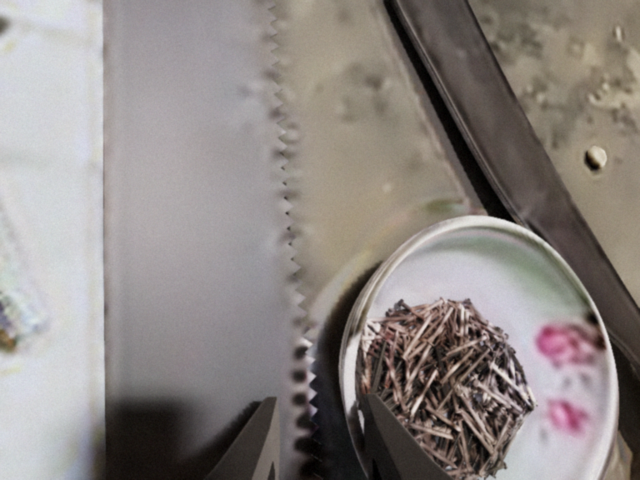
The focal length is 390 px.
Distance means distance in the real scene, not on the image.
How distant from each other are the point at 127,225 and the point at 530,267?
13.5cm

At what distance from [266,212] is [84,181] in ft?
0.17

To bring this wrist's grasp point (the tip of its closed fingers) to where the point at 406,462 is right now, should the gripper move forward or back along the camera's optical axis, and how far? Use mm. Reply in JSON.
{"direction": "back", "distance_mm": 35}

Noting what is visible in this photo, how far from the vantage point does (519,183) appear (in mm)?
161

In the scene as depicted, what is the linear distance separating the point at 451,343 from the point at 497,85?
4.31 inches

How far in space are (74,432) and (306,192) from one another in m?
0.10

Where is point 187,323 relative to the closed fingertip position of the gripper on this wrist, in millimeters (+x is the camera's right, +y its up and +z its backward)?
(-38, 22, -8)

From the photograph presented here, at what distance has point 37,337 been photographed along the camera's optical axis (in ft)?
0.34

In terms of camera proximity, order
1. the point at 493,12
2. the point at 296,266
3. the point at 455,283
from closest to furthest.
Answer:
the point at 296,266
the point at 455,283
the point at 493,12

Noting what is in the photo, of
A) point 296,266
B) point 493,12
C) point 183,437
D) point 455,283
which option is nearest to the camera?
point 183,437

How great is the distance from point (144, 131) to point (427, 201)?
0.10 metres

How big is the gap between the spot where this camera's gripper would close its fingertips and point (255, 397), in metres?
0.02

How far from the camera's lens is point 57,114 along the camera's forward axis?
0.360ft

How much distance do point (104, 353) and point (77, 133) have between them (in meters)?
0.06

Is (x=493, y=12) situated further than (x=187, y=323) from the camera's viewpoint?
Yes

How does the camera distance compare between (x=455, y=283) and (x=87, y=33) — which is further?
(x=455, y=283)

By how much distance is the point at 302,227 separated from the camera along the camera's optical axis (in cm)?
13.9

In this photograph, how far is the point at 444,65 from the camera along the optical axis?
6.25 inches

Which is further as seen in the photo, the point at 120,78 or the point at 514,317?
the point at 514,317

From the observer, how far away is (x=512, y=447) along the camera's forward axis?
14.8cm

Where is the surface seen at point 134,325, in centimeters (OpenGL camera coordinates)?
(-5.0, -2.3, -10.7)

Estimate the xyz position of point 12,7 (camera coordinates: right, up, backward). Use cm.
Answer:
(-8.5, 6.4, -10.9)

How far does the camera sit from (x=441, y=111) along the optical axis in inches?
6.53

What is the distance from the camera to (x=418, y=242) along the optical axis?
4.61 inches

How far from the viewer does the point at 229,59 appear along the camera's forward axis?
13.0cm

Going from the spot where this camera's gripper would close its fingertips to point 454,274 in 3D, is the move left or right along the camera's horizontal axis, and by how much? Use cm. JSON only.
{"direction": "right", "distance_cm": 5.1}

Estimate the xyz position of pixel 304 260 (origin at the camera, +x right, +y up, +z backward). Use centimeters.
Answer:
(-0.5, -0.7, -13.8)
